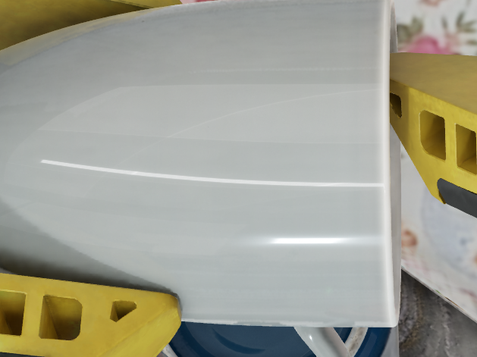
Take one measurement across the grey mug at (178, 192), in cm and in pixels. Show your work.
Real size ≈ 7.5 cm
Edges: (173, 5), (182, 321)
Size in pixels = sqrt((182 - 173)^2 + (321 - 5)^2) = 316 px
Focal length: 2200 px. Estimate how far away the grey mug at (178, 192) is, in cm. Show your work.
Depth = focal length * real size / size in pixels = 2200 * 7.5 / 316 = 52.2 cm
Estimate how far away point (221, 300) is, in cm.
51.3
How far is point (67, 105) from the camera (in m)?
0.508
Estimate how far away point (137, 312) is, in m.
0.504
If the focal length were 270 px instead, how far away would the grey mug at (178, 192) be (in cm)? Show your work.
Depth = focal length * real size / size in pixels = 270 * 7.5 / 316 = 6.4 cm
